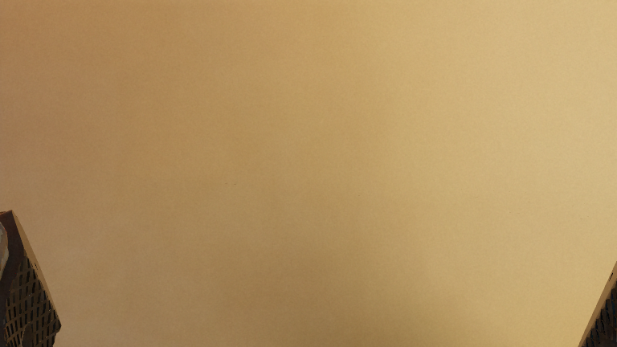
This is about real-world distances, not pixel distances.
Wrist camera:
point (242, 21)–point (145, 283) distance: 12 cm
point (564, 49) depth from viewpoint: 26 cm
depth reading for point (145, 283): 27 cm
distance camera to point (26, 120): 27 cm
measured depth of point (242, 21): 27 cm
